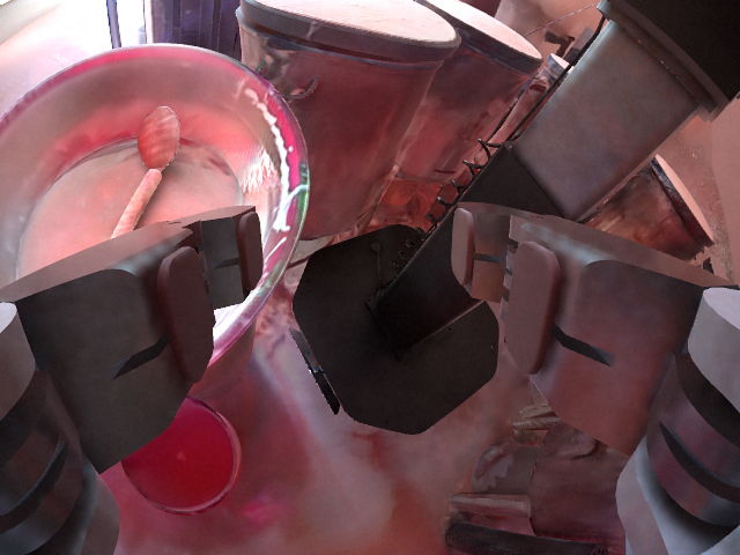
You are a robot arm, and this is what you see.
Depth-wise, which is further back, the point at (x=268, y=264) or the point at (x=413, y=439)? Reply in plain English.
The point at (x=413, y=439) lies farther out.
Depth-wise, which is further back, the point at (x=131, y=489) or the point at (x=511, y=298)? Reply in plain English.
The point at (x=131, y=489) lies farther out.
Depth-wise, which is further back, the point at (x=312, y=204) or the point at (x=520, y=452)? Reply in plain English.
The point at (x=520, y=452) lies farther out.
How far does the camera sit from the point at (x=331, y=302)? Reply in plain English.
Around 760 millimeters.
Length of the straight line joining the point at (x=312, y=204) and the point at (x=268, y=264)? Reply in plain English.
Close to 371 millimeters.
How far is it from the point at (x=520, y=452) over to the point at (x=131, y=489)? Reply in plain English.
approx 1162 millimeters
